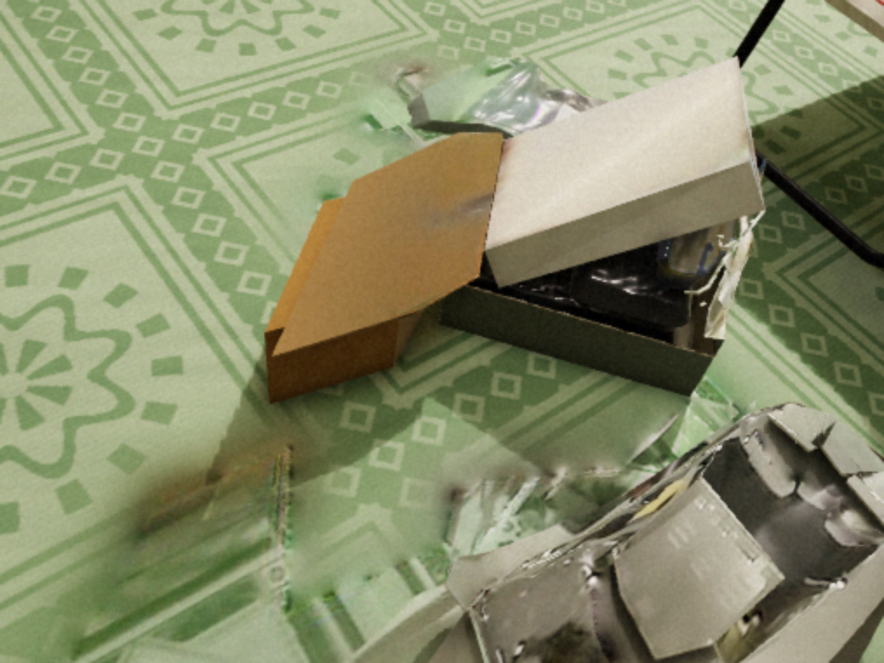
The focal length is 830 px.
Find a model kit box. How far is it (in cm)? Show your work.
Location: (545, 194)
Edge pixels: (492, 208), (751, 133)
Apparent size = √((751 - 492)² + (208 - 133)²) = 270 px
Physical size ≈ 21.6 cm
Depth = focal length · physical size / apparent size = 830 · 21.6 / 270 = 66.4 cm
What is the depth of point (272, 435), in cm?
66.1
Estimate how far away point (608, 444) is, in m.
0.708
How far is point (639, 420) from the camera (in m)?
0.729
